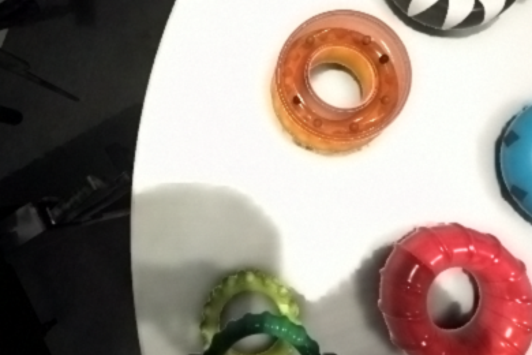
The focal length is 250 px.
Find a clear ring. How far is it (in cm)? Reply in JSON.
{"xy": [366, 120], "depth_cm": 14.3}
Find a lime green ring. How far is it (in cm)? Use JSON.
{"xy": [263, 281], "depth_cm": 16.7}
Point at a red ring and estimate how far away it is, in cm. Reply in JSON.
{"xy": [426, 257], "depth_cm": 15.4}
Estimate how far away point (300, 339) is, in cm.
11.4
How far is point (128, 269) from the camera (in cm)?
122.5
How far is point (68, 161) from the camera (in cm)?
127.3
